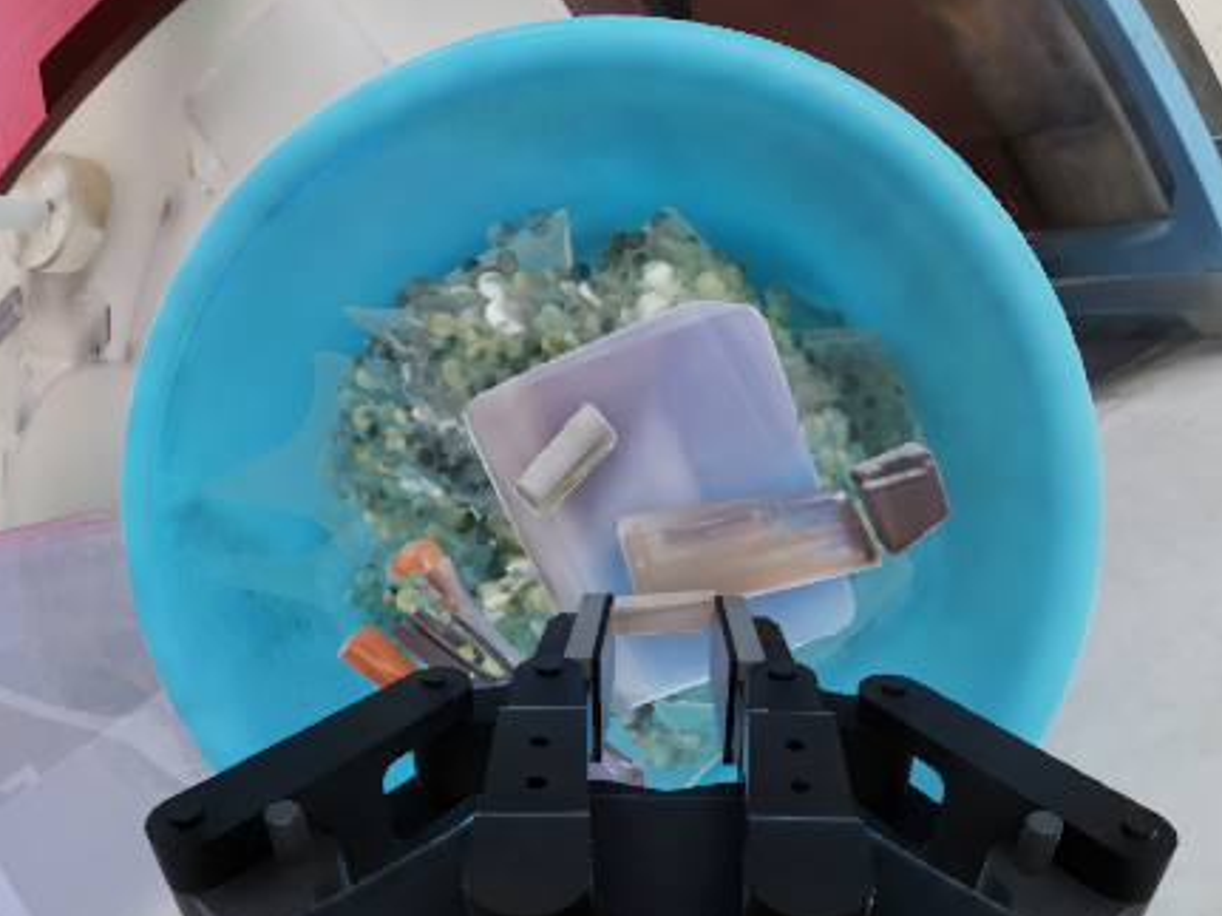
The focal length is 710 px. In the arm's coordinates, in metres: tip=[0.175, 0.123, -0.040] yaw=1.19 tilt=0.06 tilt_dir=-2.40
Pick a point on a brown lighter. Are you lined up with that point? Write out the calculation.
Brown lighter: pixel (656, 543)
Where the gripper would land: (666, 615)
Gap right in the image ≈ -0.002 m
Gap up in the image ≈ 0.021 m
Image right, in the arm's axes = (cos(yaw), sin(yaw)) = (cos(1.19), sin(1.19)) = (0.372, 0.928)
Image up, in the arm's axes = (-sin(yaw), cos(yaw)) = (-0.928, 0.372)
Move = gap right · image right + gap up · image up = -0.002 · (0.372, 0.928) + 0.021 · (-0.928, 0.372) = (-0.020, 0.006) m
Goal = tip + move = (0.175, 0.123) + (-0.020, 0.006) = (0.155, 0.129) m
Length of the move = √((-0.020)² + 0.006²) = 0.021 m
Lined up (within 0.02 m)? 0.021 ≥ 0.02, so no
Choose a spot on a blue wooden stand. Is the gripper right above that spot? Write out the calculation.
Blue wooden stand: pixel (1220, 233)
Where the gripper would land: (666, 615)
Gap right in the image ≈ 0.340 m
Gap up in the image ≈ 0.171 m
Image right, in the arm's axes = (cos(yaw), sin(yaw)) = (cos(1.19), sin(1.19)) = (0.372, 0.928)
Image up, in the arm's axes = (-sin(yaw), cos(yaw)) = (-0.928, 0.372)
Move = gap right · image right + gap up · image up = 0.340 · (0.372, 0.928) + 0.171 · (-0.928, 0.372) = (-0.032, 0.379) m
Goal = tip + move = (0.175, 0.123) + (-0.032, 0.379) = (0.143, 0.502) m
Length of the move = √((-0.032)² + 0.379²) = 0.380 m
Lined up (within 0.02 m)? 0.380 ≥ 0.02, so no
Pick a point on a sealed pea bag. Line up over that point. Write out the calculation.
Sealed pea bag: pixel (440, 336)
Where the gripper would land: (666, 615)
Gap right in the image ≈ -0.064 m
Gap up in the image ≈ 0.068 m
Image right, in the arm's axes = (cos(yaw), sin(yaw)) = (cos(1.19), sin(1.19)) = (0.372, 0.928)
Image up, in the arm's axes = (-sin(yaw), cos(yaw)) = (-0.928, 0.372)
Move = gap right · image right + gap up · image up = -0.064 · (0.372, 0.928) + 0.068 · (-0.928, 0.372) = (-0.087, -0.034) m
Goal = tip + move = (0.175, 0.123) + (-0.087, -0.034) = (0.088, 0.089) m
Length of the move = √((-0.087)² + (-0.034)²) = 0.093 m
Lined up to begin with (within 0.02 m)? 0.093 ≥ 0.02, so no
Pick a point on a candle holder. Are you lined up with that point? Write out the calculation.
Candle holder: pixel (55, 188)
Where the gripper would land: (666, 615)
Gap right in the image ≈ -0.268 m
Gap up in the image ≈ 0.151 m
Image right, in the arm's axes = (cos(yaw), sin(yaw)) = (cos(1.19), sin(1.19)) = (0.372, 0.928)
Image up, in the arm's axes = (-sin(yaw), cos(yaw)) = (-0.928, 0.372)
Move = gap right · image right + gap up · image up = -0.268 · (0.372, 0.928) + 0.151 · (-0.928, 0.372) = (-0.240, -0.193) m
Goal = tip + move = (0.175, 0.123) + (-0.240, -0.193) = (-0.065, -0.070) m
Length of the move = √((-0.240)² + (-0.193)²) = 0.308 m
Lined up (within 0.02 m)? 0.308 ≥ 0.02, so no
